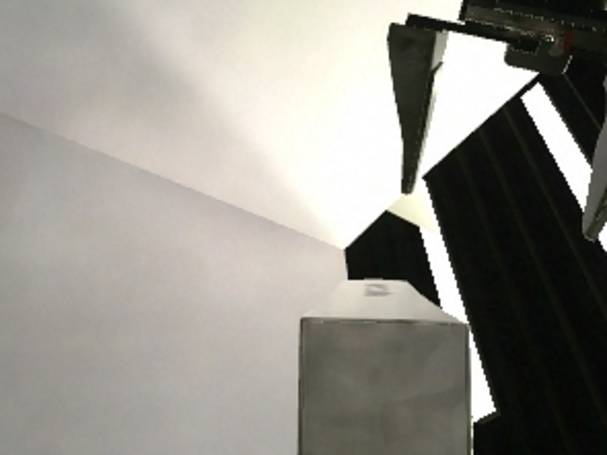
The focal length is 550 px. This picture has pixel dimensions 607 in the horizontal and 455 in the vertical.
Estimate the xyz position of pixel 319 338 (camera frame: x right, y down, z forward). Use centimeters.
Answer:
(0.5, 2.8, 14.1)

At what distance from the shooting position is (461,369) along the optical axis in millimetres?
136

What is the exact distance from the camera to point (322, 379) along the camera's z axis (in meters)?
0.14

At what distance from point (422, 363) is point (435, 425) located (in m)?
0.01

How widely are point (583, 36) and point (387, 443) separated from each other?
0.610ft

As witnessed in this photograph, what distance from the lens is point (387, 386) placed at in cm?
13.8

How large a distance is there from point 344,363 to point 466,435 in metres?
0.04

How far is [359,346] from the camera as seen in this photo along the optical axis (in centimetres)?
13.9

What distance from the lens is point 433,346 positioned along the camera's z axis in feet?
0.45

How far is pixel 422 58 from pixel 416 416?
164 millimetres

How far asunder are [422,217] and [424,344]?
1.32 meters

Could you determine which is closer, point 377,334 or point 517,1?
point 377,334

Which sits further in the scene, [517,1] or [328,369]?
[517,1]

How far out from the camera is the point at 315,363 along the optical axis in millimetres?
141

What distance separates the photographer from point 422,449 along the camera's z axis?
136 millimetres

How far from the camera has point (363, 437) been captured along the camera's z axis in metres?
0.14

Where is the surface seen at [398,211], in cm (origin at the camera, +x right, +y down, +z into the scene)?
(23.8, -4.2, 135.9)

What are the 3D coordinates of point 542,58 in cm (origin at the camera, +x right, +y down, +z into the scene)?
(15.7, -11.1, 34.5)

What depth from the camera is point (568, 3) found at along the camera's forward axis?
0.23m
